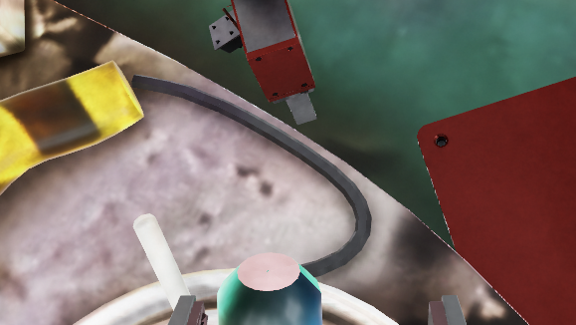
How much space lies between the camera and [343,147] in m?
0.986

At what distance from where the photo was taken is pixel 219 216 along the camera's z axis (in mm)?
415

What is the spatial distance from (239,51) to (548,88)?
1.637ft

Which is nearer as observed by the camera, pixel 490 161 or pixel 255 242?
pixel 255 242

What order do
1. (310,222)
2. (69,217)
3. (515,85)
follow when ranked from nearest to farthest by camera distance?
1. (310,222)
2. (69,217)
3. (515,85)

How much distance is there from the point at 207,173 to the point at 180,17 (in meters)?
0.725

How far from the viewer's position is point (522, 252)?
632 mm

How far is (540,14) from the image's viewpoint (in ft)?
3.249

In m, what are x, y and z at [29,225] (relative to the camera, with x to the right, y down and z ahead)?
(-0.138, 0.033, 0.437)

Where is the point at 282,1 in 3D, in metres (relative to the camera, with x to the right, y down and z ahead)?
(-0.005, -0.126, 0.617)

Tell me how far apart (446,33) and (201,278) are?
2.718ft

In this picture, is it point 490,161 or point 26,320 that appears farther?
point 490,161

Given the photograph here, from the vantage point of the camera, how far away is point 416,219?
1.282 ft

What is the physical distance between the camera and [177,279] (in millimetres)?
219

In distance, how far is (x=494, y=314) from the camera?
366mm

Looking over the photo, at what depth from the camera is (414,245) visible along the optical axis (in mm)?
386

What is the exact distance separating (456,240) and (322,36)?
0.474 meters

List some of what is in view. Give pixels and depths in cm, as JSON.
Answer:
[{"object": "black power cord", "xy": [221, 108], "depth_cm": 42.7}]
